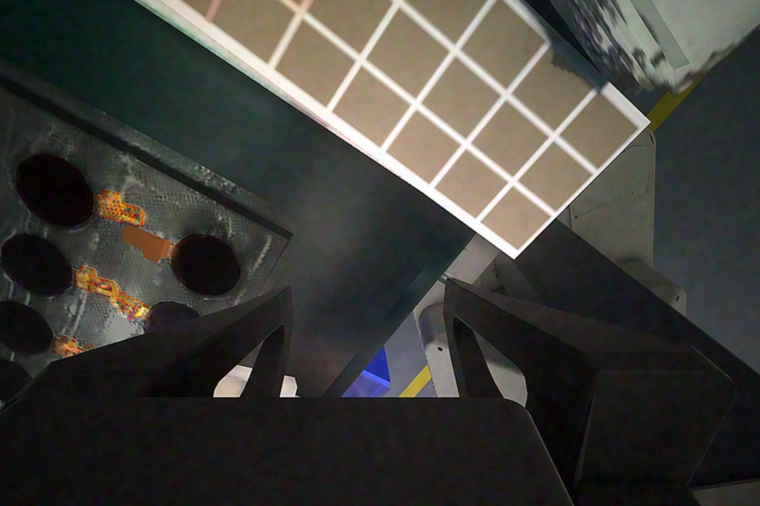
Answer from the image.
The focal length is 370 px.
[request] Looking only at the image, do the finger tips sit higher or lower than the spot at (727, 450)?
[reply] Higher.
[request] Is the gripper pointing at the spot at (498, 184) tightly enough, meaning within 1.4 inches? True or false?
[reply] False.
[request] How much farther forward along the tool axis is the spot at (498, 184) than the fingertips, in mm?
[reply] 81 millimetres.
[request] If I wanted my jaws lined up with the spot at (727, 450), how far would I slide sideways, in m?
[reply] 0.269 metres to the right.
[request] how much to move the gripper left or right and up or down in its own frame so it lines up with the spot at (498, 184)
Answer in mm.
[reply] 69 millimetres to the right, 18 millimetres up.
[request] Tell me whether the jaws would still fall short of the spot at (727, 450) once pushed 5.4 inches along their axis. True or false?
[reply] False.
